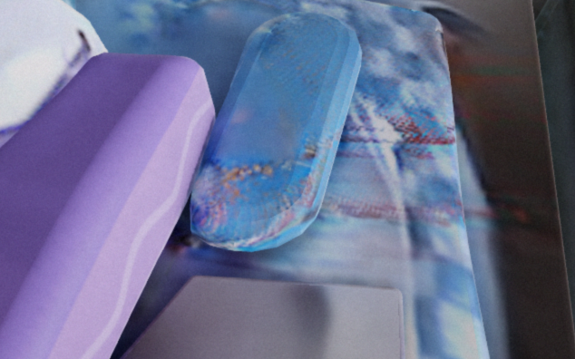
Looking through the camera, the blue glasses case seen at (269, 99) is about 23.9 centimetres away.
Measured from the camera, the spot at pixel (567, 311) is 21.7 centimetres away.
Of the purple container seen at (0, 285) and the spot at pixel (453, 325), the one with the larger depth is the spot at pixel (453, 325).
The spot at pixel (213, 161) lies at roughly 21.9 centimetres from the camera.
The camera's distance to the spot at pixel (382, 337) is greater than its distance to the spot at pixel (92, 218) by 3.8 centimetres.
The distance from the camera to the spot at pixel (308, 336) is 19.4 centimetres.
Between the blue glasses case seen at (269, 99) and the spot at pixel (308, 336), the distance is 11.2 centimetres.
